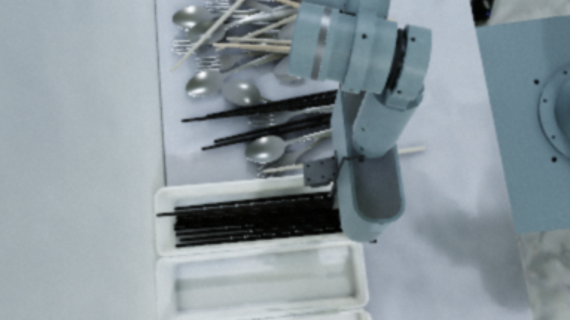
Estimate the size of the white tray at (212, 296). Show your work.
True size ≈ 27.7 cm
Opposite edges: (156, 293), (365, 272)
Size in pixels = sqrt((365 - 156)^2 + (293 - 272)^2) = 210 px
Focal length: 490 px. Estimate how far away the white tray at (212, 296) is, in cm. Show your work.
Distance = focal length * true size / size in pixels = 490 * 27.7 / 210 = 64.6 cm
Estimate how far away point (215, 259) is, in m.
0.70
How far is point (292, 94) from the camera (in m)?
0.75
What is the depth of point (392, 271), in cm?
69.8
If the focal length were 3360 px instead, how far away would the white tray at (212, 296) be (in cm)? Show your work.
Distance = focal length * true size / size in pixels = 3360 * 27.7 / 210 = 443.2 cm
